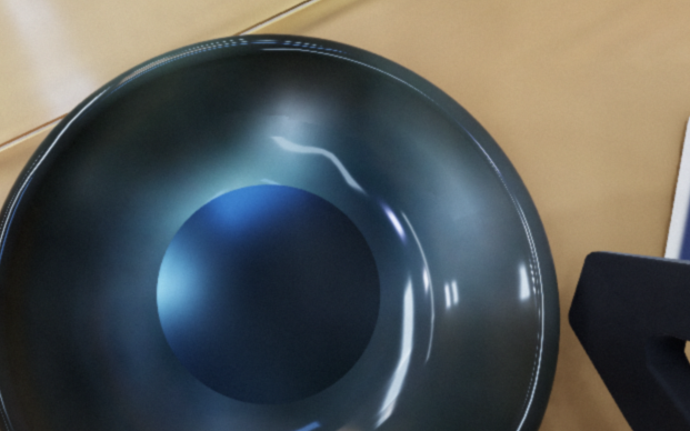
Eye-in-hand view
What distance is the point at (x=440, y=222) from the camera at, in centimetres? No need to be exact. Answer: About 9 centimetres.
So how far away from us is the point at (x=233, y=406) in this picture, in centimetres? No need to be exact. Answer: Around 8 centimetres.
How far away from the viewer does the dark glossy bowl located at (x=220, y=268) sit, in centimetres? No need to be exact. Answer: Approximately 8 centimetres.
Tell me how far it is between the point at (x=591, y=268) and the dark glossy bowl located at (x=220, y=268). Give it in centimetres. No need to be exact. Answer: Approximately 7 centimetres.
The point at (x=591, y=268) is how far from the camera, in centimetres? No need to be exact. Answer: About 8 centimetres.
i need the depth for the point at (x=190, y=224)
Give it in centimetres. No need to be exact. Answer: It's about 8 centimetres away.
Could you work out the distance between the point at (x=440, y=222) and the point at (x=190, y=224), in centimetres? No need to be exact. Answer: Roughly 5 centimetres.
